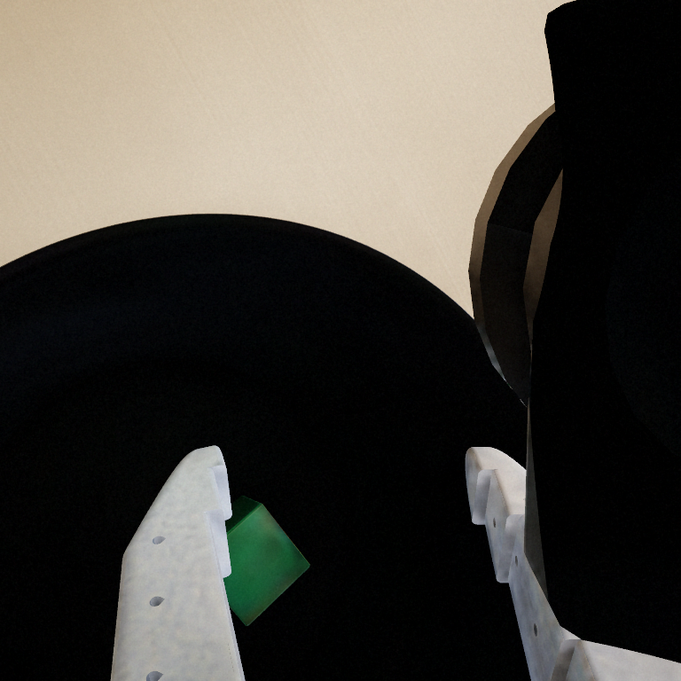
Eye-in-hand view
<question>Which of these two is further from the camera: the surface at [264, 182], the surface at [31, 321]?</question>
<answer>the surface at [264, 182]</answer>
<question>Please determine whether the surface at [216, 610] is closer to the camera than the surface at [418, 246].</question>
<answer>yes</answer>
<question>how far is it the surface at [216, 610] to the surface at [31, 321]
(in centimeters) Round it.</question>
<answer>6 centimetres</answer>
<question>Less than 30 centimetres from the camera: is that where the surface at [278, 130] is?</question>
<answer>yes</answer>
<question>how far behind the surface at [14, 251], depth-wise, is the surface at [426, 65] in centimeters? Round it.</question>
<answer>5 centimetres</answer>
